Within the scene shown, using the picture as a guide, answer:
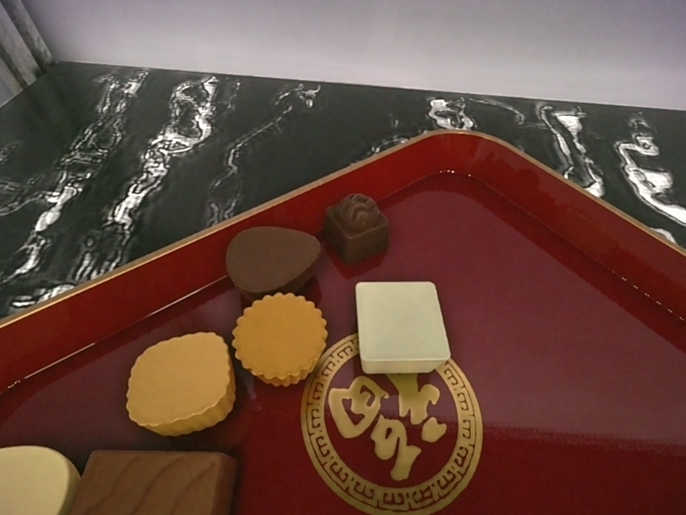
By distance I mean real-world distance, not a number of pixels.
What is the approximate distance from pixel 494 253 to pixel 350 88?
158 mm

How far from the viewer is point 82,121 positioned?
8.47 inches

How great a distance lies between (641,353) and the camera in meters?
0.130

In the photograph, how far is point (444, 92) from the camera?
25.1cm

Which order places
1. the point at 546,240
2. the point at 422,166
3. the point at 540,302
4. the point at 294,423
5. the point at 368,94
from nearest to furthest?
1. the point at 294,423
2. the point at 540,302
3. the point at 546,240
4. the point at 422,166
5. the point at 368,94

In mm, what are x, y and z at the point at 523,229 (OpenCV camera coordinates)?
(81, -13, 166)

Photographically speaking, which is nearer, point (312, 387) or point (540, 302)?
point (312, 387)

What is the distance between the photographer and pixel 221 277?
0.143 metres

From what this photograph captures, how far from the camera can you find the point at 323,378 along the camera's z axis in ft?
0.394

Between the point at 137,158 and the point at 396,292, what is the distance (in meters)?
0.160

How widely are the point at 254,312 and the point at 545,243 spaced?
0.128m

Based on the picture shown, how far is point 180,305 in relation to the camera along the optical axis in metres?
0.135

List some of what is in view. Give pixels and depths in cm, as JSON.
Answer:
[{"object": "light tan fluted chocolate", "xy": [205, 390], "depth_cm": 9.9}, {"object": "round orange-tan chocolate", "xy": [273, 344], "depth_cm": 10.7}, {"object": "dark rounded chocolate", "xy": [275, 266], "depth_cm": 12.9}, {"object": "white square chocolate", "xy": [399, 335], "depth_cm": 11.5}]

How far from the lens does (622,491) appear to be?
0.103 m

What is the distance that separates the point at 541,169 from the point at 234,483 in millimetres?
169

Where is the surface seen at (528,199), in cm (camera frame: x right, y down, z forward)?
(8.6, -2.7, 17.2)

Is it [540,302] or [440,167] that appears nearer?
[540,302]

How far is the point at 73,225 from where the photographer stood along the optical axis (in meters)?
0.164
